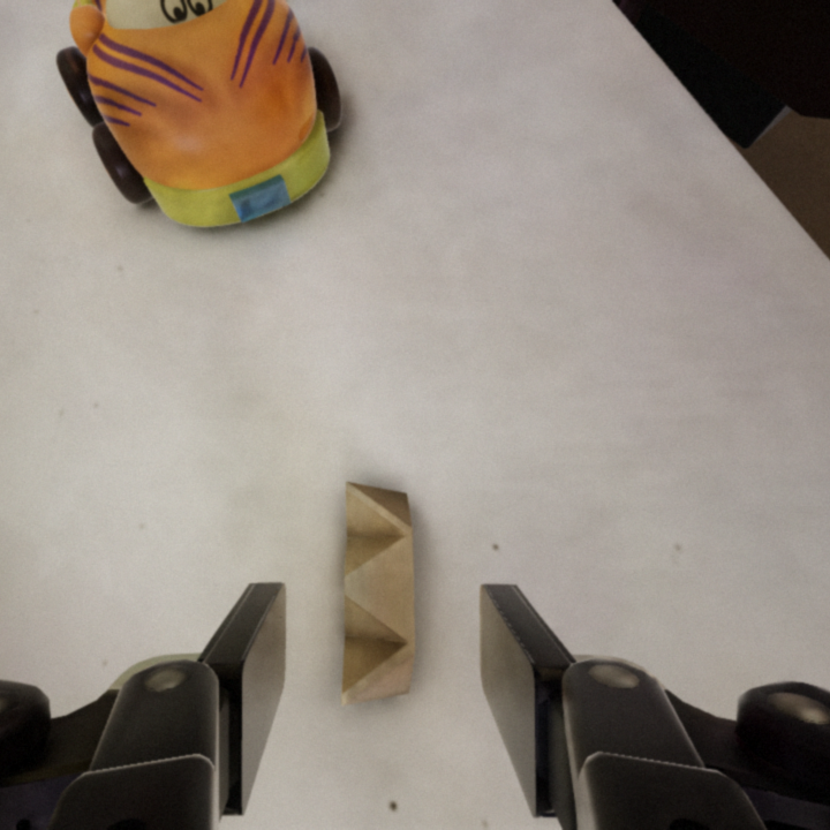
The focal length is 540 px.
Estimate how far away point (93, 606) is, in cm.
18.2
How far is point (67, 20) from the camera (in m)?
0.26
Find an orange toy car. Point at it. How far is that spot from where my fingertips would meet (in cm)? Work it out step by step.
Where the fingertips would meet: pixel (380, 628), depth: about 11.2 cm
Orange toy car: pixel (203, 145), depth: about 18.5 cm
Forward = object depth - fingertip depth = 18.5 - 11.2 = 7.3 cm
Right of the fingertips: about -5.9 cm
Down from the fingertips: about -13.8 cm
Straight-line distance = sqrt(forward^2 + right^2 + down^2) = sqrt(7.3^2 + (-5.9)^2 + (-13.8)^2) = 16.7 cm
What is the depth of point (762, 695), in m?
0.06
